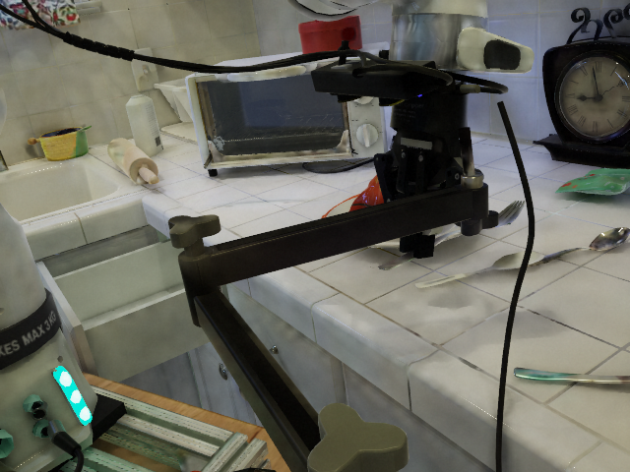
Q: Please estimate how far the green packet seen at (599,181) lies from the metal utensil seen at (624,379).
A: A straight line from the green packet seen at (599,181) to the metal utensil seen at (624,379) would be 41.7 cm long.
Q: What is the direct line distance between the white bottle seen at (143,124) and pixel (219,29)?
A: The actual distance between the white bottle seen at (143,124) and pixel (219,29) is close to 51.4 cm.
Q: Camera-to-metal utensil seen at (624,379) range?
A: The estimated depth of the metal utensil seen at (624,379) from the camera is 44.4 cm.
Q: Has the metal fork seen at (504,219) got more than 140 cm of space between it and the camera? Reply YES or NO.
A: NO
Q: What's the distance to the green packet seen at (599,181) from the camera position?
A: Looking through the camera, the green packet seen at (599,181) is about 78.8 cm away.
Q: Distance to the white bottle seen at (143,124) exceeds distance to pixel (592,446) by how much?
A: The difference in camera distance, the white bottle seen at (143,124) minus pixel (592,446), is 98.5 cm.
Q: Given pixel (163,277) and the black clock seen at (594,96), return the one farther from the camera.
A: Between pixel (163,277) and the black clock seen at (594,96), the greater distance from the camera belongs to pixel (163,277).
